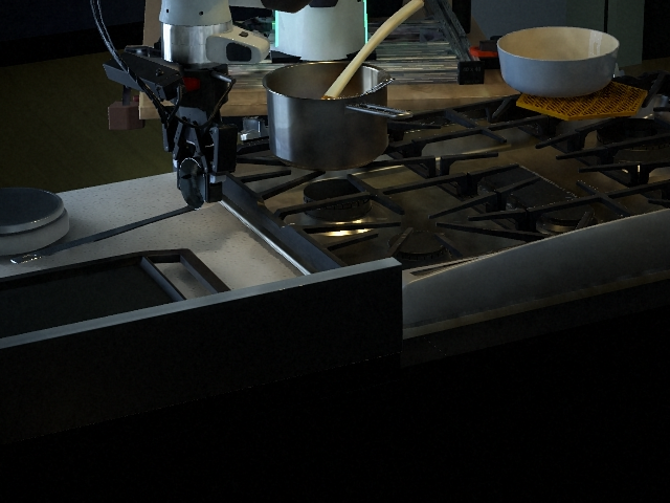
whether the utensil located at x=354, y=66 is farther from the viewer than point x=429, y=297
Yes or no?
Yes

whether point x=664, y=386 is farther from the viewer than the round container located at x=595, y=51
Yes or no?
No

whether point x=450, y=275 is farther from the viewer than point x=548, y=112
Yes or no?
No

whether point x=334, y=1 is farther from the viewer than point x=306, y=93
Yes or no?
Yes

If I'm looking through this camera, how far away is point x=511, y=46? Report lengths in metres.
2.67

